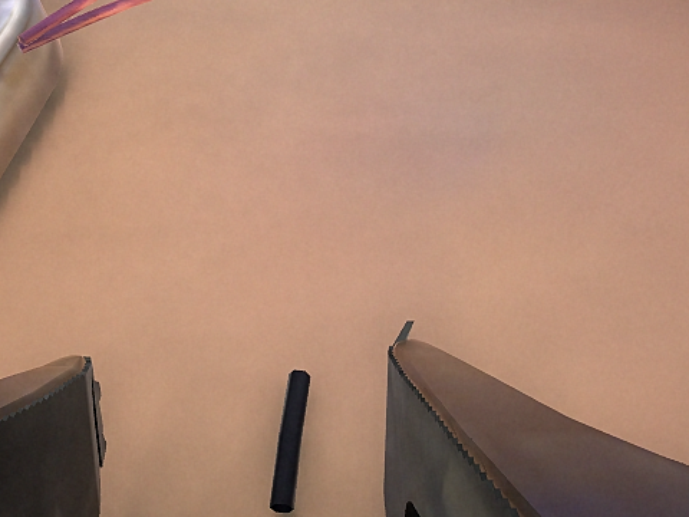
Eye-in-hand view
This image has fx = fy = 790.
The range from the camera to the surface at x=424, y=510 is 0.058 m.
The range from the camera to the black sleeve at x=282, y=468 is 0.095 m.
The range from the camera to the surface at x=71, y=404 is 0.070 m.
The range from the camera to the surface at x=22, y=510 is 0.060 m.
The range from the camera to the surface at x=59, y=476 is 0.068 m.
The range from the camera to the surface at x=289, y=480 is 0.094 m.
